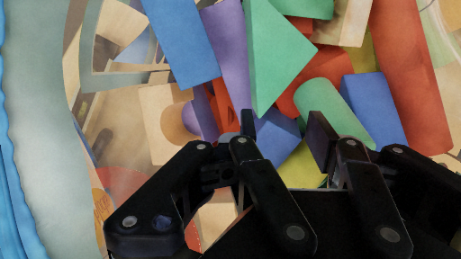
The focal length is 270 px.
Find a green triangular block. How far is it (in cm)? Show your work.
Position in the image: (276, 36)
Edges: (248, 59), (315, 54)
Span in pixels = sqrt((315 - 248)^2 + (59 - 54)^2) = 67 px
Real span: about 5.5 cm
Distance from the camera = focal length * real span / span in pixels = 270 * 5.5 / 67 = 22.2 cm
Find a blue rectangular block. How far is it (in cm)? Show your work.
Position in the image: (190, 54)
Edges: (160, 46), (205, 28)
Span in pixels = sqrt((205 - 160)^2 + (46 - 28)^2) = 48 px
Real span: about 3.6 cm
Distance from the camera = focal length * real span / span in pixels = 270 * 3.6 / 48 = 20.2 cm
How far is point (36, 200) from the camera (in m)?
0.154
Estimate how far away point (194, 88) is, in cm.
28.7
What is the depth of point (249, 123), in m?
0.144
